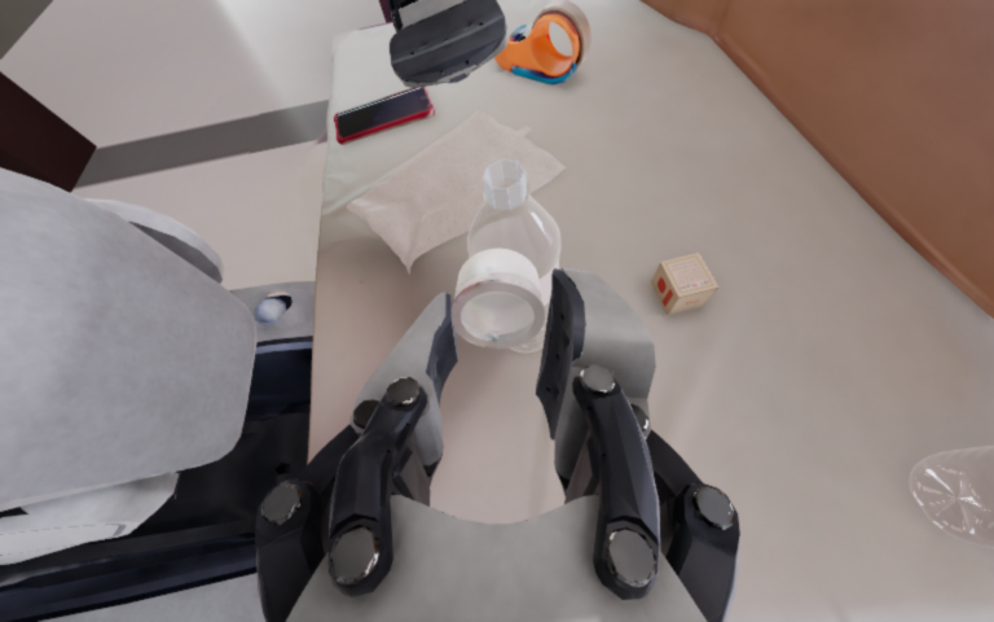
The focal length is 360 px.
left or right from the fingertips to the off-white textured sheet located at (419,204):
left
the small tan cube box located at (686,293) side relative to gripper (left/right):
right
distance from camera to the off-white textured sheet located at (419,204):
51 cm
